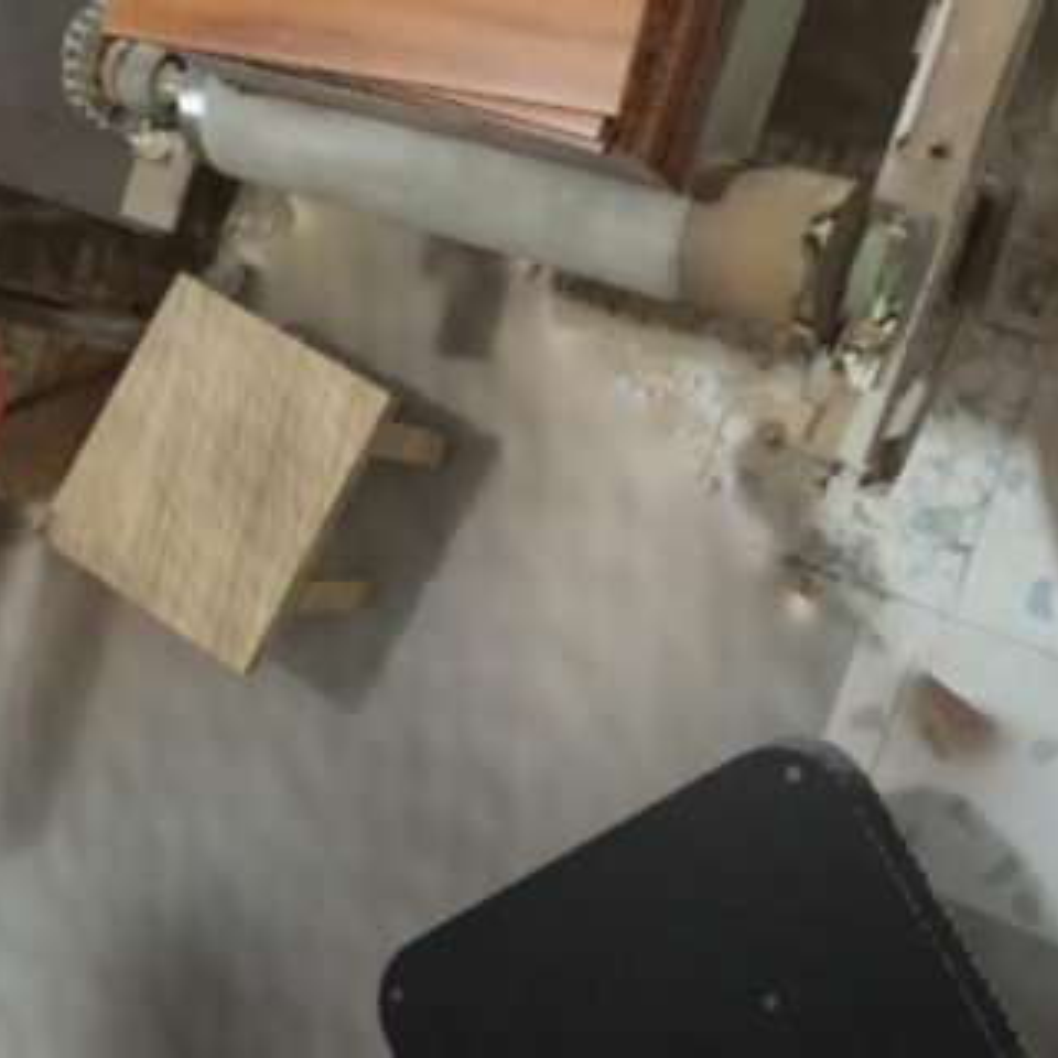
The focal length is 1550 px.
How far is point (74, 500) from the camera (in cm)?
167.1
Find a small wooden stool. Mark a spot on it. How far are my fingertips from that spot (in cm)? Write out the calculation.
Where the fingertips would meet: pixel (564, 338), depth ≈ 9.9 cm
Small wooden stool: pixel (233, 553), depth ≈ 160.1 cm
Ahead = object depth - fingertip depth = 160.1 - 9.9 = 150.2 cm
Right of the fingertips ≈ -34.1 cm
Down from the fingertips ≈ 3.8 cm
Straight-line distance = sqrt(ahead^2 + right^2 + down^2) = sqrt(150.2^2 + (-34.1)^2 + 3.8^2) = 154.1 cm
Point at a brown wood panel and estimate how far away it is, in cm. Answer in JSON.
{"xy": [547, 117], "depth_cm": 89.5}
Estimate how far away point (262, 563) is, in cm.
158.9
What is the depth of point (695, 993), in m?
1.302
